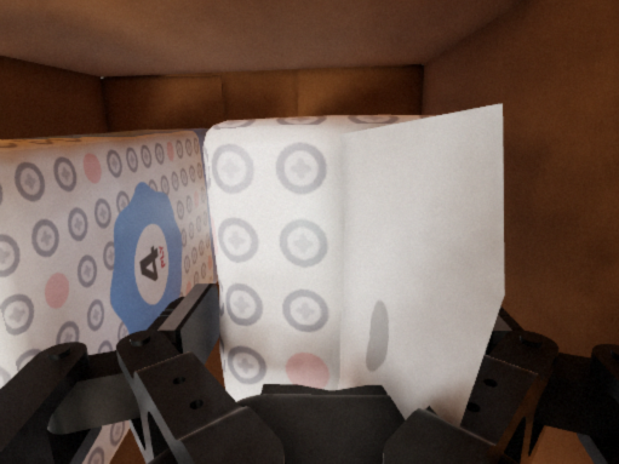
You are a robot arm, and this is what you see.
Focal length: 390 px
the surface at column 568, row 44/the surface at column 225, row 217 closer to camera:
The surface at column 225, row 217.
farther one between the surface at column 351, row 46 and the surface at column 494, row 66:
The surface at column 351, row 46.
the surface at column 557, row 53 observed depth:
16.2 cm.
measured depth of the surface at column 561, row 126:
16.0 cm.
the surface at column 292, row 414 depth:
7.7 cm.
distance between the surface at column 557, row 53 and the surface at column 561, row 126:
3.1 cm.
